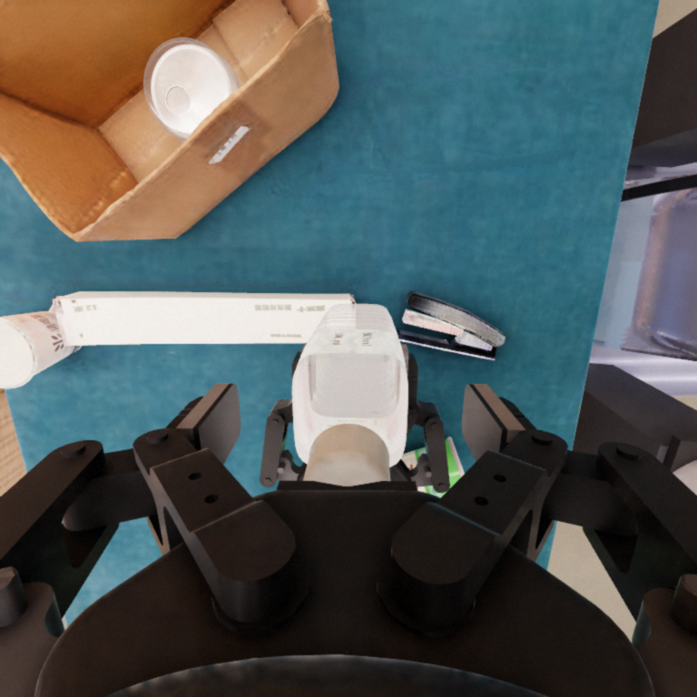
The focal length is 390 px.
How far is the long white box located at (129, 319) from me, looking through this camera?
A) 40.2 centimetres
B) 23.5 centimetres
A

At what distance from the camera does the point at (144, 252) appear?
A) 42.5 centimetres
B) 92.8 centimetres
A

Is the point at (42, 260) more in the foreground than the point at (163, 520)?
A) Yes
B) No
B

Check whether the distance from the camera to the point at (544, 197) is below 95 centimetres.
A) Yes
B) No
A

